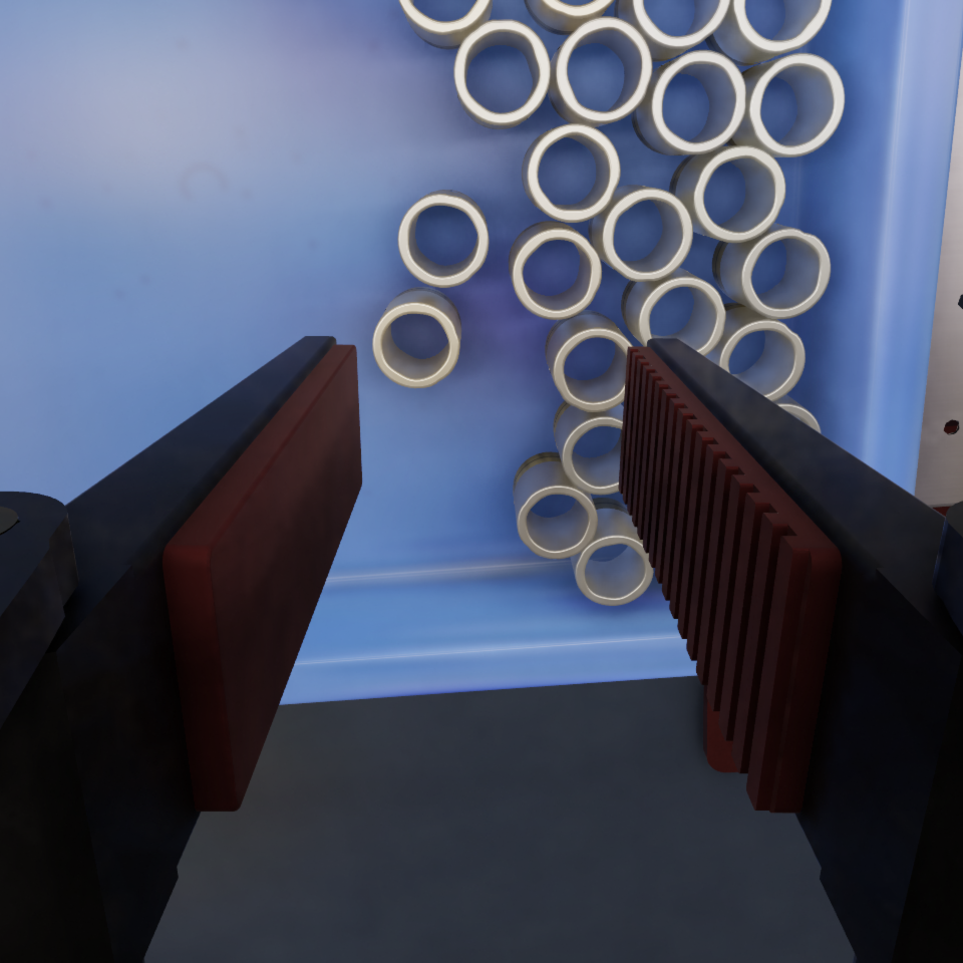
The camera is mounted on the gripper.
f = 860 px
**Question:** State whether the sleeve located at (718, 74) appears left or right of the gripper.
Options: right | left
**Answer:** right

**Question:** State whether pixel (774, 293) appears left or right of the gripper.
Options: left | right
**Answer:** right

**Question:** State whether pixel (410, 293) appears left or right of the gripper.
Options: left | right
**Answer:** left

**Question:** Tool tip moves 30 centimeters along its heading. Still short of the sleeve located at (718, 74) afterwards?
Options: No | Yes
**Answer:** No

**Question:** How far forward along the gripper's axis does pixel (410, 293) sit relative to the gripper's fingertips?
Options: 12.5 centimeters | 3.7 centimeters | 22.9 centimeters | 6.8 centimeters
**Answer:** 12.5 centimeters

**Question:** Measure how far the sleeve located at (718, 74) sits above or below the gripper's centerline in the wrist view.
Options: down by 5.5 centimeters | up by 5.5 centimeters
**Answer:** up by 5.5 centimeters

**Question:** Pixel (462, 319), left or right of the fingertips, and how much in cm?
**Answer:** Left by 0.7 centimeters

